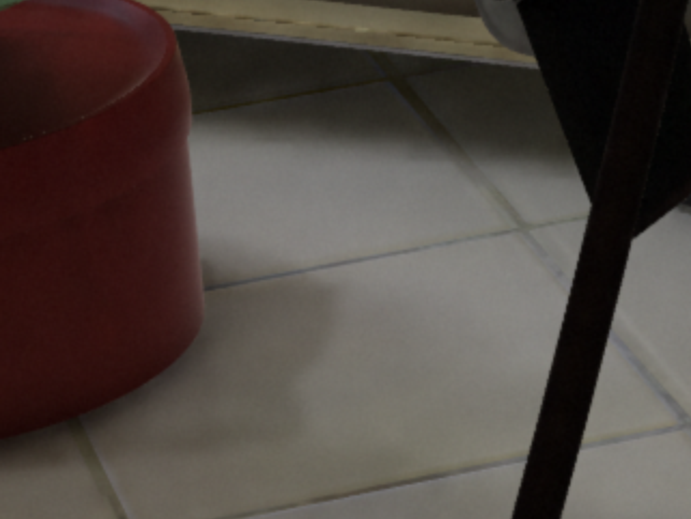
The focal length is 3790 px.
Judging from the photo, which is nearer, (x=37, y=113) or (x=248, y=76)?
(x=37, y=113)

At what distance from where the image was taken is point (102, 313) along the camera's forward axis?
0.757 meters

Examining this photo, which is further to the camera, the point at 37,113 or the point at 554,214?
the point at 554,214

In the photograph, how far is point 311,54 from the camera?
3.119ft

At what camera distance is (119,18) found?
2.647 ft

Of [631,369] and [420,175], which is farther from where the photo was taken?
[420,175]

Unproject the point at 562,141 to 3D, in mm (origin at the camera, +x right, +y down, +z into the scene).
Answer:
(50, -27, 878)

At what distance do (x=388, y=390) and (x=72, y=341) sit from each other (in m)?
0.064

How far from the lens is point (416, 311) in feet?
2.603

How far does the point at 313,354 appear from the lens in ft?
2.552

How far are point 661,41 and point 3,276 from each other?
1.407ft

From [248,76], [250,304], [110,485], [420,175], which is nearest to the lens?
[110,485]

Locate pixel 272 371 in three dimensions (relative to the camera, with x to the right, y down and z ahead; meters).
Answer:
(-0.015, 0.023, 0.772)

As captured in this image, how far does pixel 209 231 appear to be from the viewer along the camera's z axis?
847 millimetres

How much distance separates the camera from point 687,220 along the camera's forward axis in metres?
0.824

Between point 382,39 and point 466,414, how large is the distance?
15.7 cm

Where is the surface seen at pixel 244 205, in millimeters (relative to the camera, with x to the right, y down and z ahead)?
(-23, -12, 859)

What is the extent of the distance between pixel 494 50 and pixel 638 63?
1.770ft

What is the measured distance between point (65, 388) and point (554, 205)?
0.139 meters

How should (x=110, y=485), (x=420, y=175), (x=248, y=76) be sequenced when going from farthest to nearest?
(x=248, y=76)
(x=420, y=175)
(x=110, y=485)

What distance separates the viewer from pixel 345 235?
836mm

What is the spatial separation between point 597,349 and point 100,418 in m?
0.441

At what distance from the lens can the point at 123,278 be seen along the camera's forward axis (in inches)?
29.89
